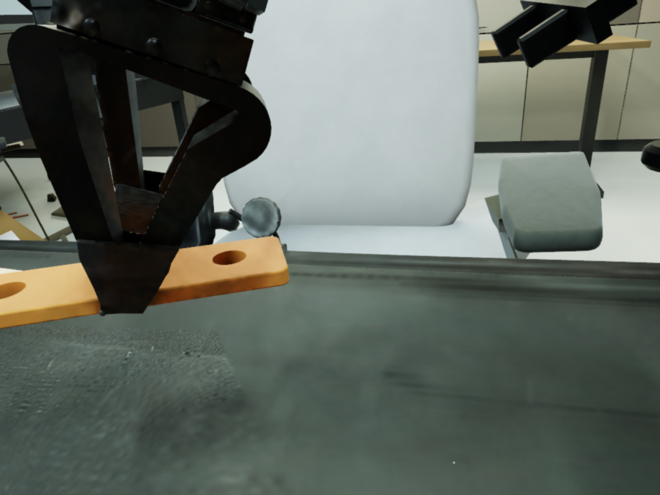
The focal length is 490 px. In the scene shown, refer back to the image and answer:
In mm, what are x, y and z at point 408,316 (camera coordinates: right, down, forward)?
(42, 37, 263)

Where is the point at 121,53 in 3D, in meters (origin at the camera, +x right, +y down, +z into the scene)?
(-0.042, -0.039, 0.099)

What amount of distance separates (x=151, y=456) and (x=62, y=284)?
0.08 meters

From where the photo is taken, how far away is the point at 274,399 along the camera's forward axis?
0.21 metres

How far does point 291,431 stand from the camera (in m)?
0.19

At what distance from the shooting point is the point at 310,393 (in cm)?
21.3

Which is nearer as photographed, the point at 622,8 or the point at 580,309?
the point at 580,309

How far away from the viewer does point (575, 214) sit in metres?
0.48

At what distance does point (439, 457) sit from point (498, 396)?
0.140 ft

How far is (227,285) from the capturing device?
15.6 centimetres

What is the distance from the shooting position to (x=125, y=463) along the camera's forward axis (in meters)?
0.19

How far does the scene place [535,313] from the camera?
0.26m

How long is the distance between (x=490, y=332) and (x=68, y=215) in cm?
19.7

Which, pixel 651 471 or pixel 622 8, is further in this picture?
pixel 622 8

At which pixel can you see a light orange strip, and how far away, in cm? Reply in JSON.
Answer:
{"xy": [220, 267], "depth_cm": 16.3}

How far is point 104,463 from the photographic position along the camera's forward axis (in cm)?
18.6

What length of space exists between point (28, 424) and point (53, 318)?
3.58 inches

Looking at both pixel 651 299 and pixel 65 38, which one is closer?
pixel 65 38
